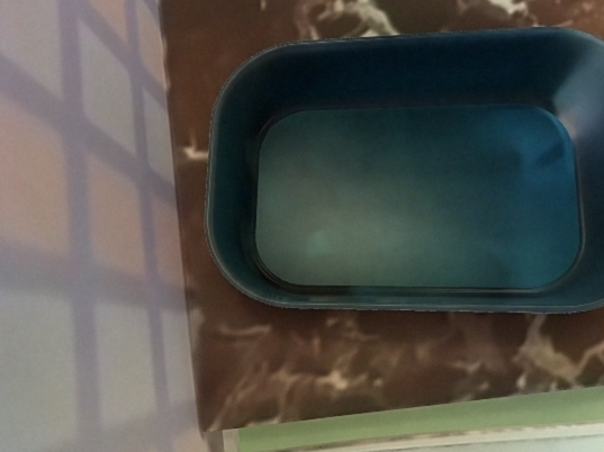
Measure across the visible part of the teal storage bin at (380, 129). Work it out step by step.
Real size ≈ 16.4 cm
Opposite edges: (434, 32), (434, 310)
Size in pixels = 310 − 32 = 278 px
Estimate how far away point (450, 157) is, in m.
0.310
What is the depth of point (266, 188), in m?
0.323
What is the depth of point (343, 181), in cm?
31.6
